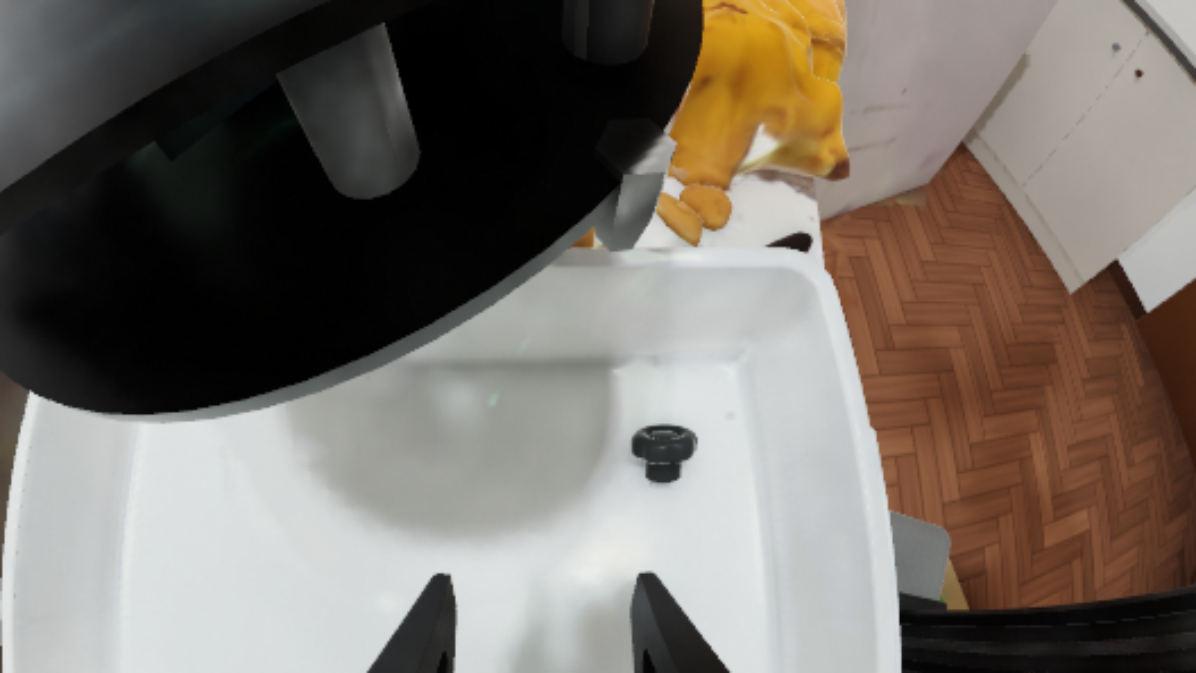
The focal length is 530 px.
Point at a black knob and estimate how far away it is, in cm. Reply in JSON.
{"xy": [671, 443], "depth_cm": 25.4}
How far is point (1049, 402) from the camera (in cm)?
100.2
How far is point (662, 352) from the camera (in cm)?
30.3
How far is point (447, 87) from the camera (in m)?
0.080
